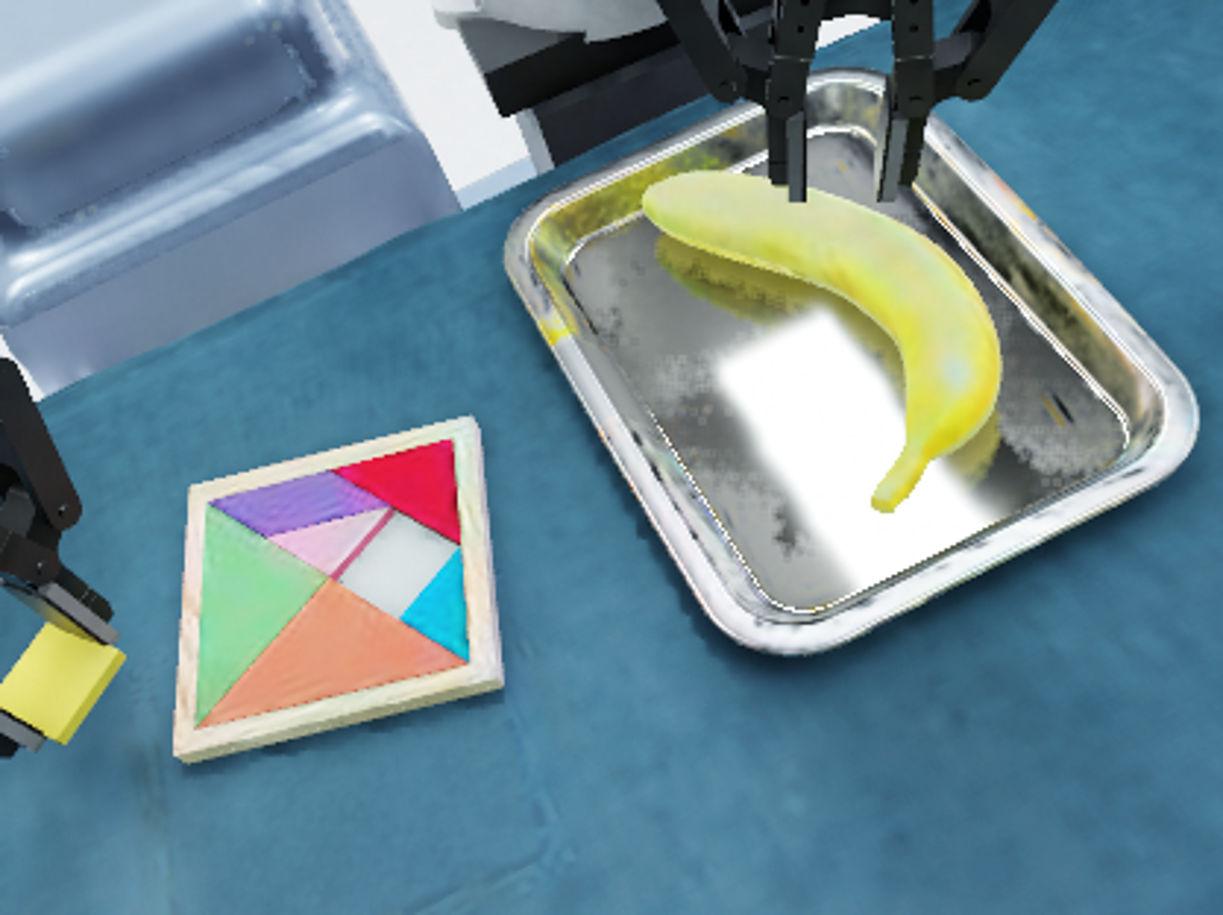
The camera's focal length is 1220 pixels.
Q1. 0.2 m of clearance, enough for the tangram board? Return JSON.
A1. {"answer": true}

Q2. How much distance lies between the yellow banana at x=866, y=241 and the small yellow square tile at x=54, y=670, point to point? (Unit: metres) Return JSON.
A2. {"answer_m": 0.323}

